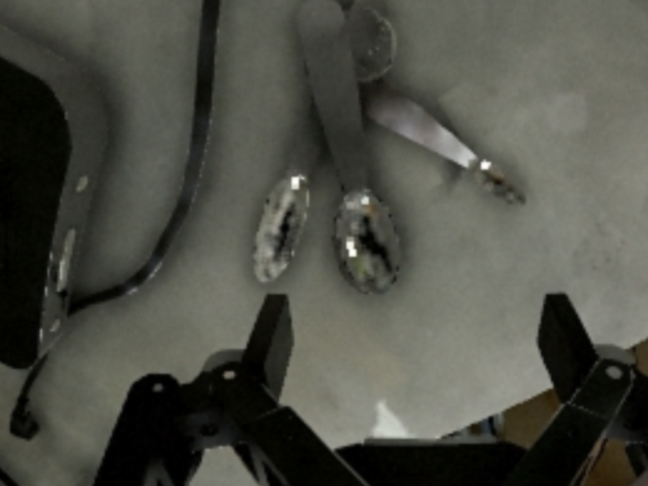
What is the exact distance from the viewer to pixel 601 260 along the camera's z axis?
0.207m

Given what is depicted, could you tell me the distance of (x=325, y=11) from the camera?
17.1cm

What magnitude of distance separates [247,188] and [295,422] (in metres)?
0.135

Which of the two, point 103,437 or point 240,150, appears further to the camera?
point 103,437

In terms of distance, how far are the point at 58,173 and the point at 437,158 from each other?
16.0 cm

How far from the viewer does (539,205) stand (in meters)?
0.202

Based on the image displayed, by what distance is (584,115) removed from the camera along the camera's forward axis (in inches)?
7.15

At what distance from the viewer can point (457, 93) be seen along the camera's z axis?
0.616ft

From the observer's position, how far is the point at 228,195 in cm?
22.3

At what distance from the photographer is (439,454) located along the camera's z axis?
98 mm

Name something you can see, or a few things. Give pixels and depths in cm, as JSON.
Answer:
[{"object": "metal utensil", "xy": [340, 88], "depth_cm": 18.4}]

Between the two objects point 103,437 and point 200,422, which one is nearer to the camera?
point 200,422

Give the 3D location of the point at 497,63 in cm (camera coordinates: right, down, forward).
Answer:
(6.8, -7.2, 18.0)

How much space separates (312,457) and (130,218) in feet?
0.587

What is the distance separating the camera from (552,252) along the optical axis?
0.689 ft

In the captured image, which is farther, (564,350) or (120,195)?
(120,195)

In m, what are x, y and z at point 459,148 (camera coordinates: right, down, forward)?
(0.055, -0.039, 0.193)

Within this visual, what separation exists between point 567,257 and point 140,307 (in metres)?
0.220
